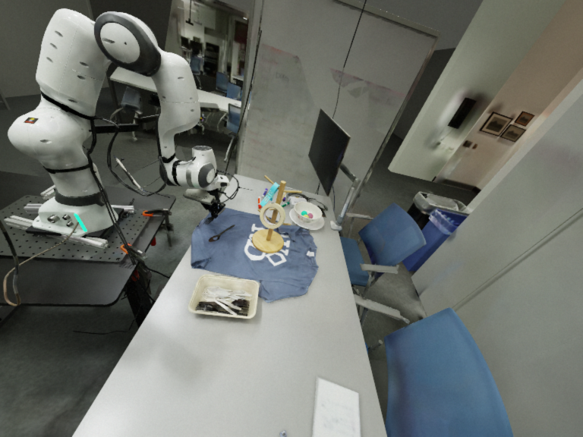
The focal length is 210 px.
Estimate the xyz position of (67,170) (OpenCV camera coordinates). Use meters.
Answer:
(-0.650, -0.140, 0.596)

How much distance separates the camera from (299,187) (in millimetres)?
2204

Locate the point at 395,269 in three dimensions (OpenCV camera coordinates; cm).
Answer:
(62.8, 31.1, 124.7)

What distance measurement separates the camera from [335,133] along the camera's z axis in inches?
48.52

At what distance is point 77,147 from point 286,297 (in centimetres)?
81.7

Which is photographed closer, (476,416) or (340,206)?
(476,416)

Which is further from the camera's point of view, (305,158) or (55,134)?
(305,158)

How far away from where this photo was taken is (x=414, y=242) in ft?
4.101

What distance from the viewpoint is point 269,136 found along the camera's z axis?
6.247 ft

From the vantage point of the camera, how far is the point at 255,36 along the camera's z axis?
4.849 ft

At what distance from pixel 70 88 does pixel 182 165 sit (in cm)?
31.3

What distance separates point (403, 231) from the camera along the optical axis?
1.377 m

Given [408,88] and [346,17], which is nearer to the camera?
[346,17]

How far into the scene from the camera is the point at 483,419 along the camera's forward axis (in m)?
0.582

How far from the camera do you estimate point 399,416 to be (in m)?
0.752

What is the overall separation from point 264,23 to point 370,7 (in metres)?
0.721

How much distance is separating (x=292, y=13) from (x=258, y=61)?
0.374 meters
